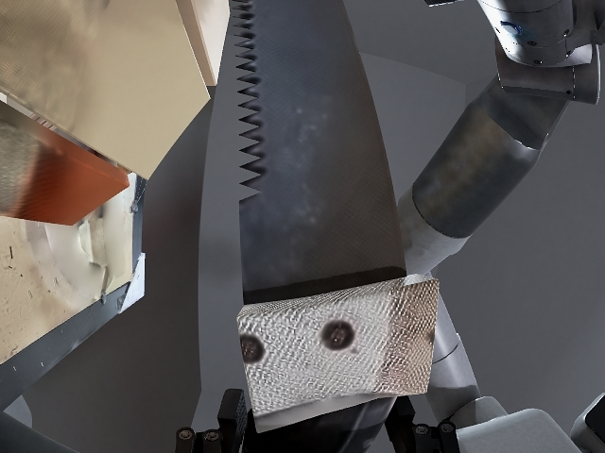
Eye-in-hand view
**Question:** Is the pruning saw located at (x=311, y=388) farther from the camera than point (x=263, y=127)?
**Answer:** No.

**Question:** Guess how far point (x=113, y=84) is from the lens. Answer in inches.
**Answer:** Close to 2.9 in.

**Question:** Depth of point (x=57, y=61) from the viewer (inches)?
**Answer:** Point (x=57, y=61) sits about 1.9 in away.

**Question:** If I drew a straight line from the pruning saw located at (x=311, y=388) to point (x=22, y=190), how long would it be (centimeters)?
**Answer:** My estimate is 13.2 cm.

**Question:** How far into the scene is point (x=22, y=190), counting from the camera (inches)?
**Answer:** It's about 2.9 in away.

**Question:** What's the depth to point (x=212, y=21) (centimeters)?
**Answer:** That's 10.3 cm.

